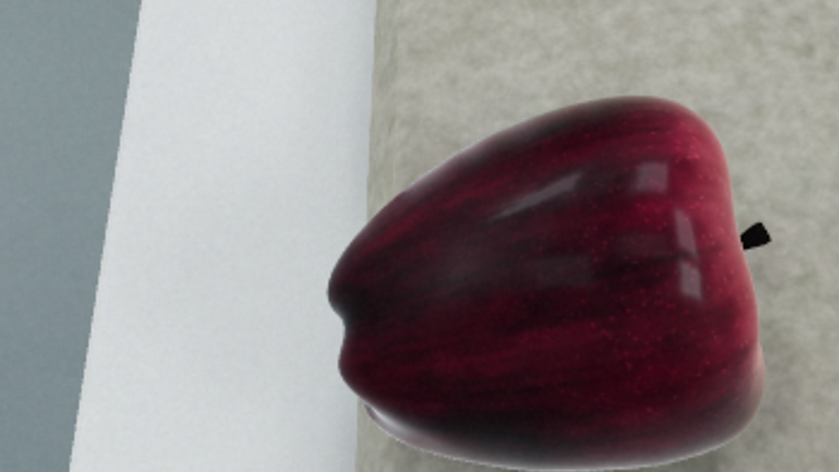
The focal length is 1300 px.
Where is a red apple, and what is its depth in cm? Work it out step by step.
Position in the image: (487, 283)
Endpoints: (342, 326), (747, 263)
Size in pixels = sqrt((747 - 342)^2 + (326 - 263)^2) = 410 px
Physical size: about 6.9 cm
Distance from the camera = focal length * physical size / size in pixels = 1300 * 6.9 / 410 = 21.9 cm
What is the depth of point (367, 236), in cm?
23.4
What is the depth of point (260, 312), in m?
0.339
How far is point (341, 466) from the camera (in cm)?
31.6
